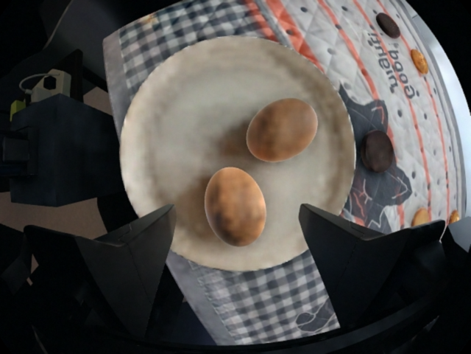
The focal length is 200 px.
What advance is still needed to bring the fingertips level with the swirled golden cookie @ (416,55)? (in mm) 99
Is the gripper to the left of the swirled golden cookie @ (416,55) in the image? Write 1 for yes and 0 for no. 1
State the lateral offset of the brown egg @ (295,120) with respect to the gripper tips. (in mm) right 38
How far forward along the gripper's axis does the dark brown round cookie @ (374,154) sit relative to the gripper's fingertips? (in mm) 55
Could you work out the full three-part move from my fingertips to the point at (305,144)? (in mm) right 47 / up 36 / forward 28
Determine the lateral and vertical displacement of the end effector required to align it with the dark brown round cookie @ (374,154) in the end effector's frame. (in mm) right 140 / up 24
How far must the jaws travel forward to reach the level of the brown egg @ (295,120)? (in mm) 25
